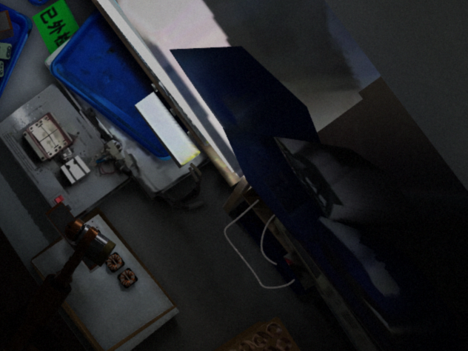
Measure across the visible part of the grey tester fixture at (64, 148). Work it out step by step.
Physical span ≈ 27.8 cm
Edge pixels: (28, 100), (103, 200)
Apparent span = √((103 - 28)² + (200 - 100)²) = 125 px
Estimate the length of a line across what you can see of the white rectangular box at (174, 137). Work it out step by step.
Physical span ≈ 16.3 cm
Edge pixels: (145, 97), (191, 160)
Apparent span = √((191 - 145)² + (160 - 97)²) = 78 px
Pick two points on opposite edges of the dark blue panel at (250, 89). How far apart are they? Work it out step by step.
Physical span ≈ 14.3 cm
Edge pixels: (219, 124), (268, 71)
Apparent span = √((268 - 219)² + (124 - 71)²) = 72 px
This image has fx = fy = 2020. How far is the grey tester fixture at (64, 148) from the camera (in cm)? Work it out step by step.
Distance from the camera = focal length × physical span / apparent span = 2020 × 27.8 / 125 = 449.2 cm
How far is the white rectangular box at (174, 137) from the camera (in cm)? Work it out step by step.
Distance from the camera = focal length × physical span / apparent span = 2020 × 16.3 / 78 = 422.1 cm
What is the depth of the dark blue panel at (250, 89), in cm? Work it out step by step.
Distance from the camera = focal length × physical span / apparent span = 2020 × 14.3 / 72 = 401.2 cm
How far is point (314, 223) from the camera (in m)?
3.96
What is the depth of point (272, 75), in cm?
401.6
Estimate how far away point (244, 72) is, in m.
4.02
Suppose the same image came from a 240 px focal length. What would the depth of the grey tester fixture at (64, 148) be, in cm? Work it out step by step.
Distance from the camera = focal length × physical span / apparent span = 240 × 27.8 / 125 = 53.4 cm
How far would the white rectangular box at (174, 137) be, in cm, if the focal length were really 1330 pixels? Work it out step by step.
Distance from the camera = focal length × physical span / apparent span = 1330 × 16.3 / 78 = 277.9 cm
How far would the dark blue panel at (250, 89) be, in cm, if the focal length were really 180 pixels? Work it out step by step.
Distance from the camera = focal length × physical span / apparent span = 180 × 14.3 / 72 = 35.8 cm
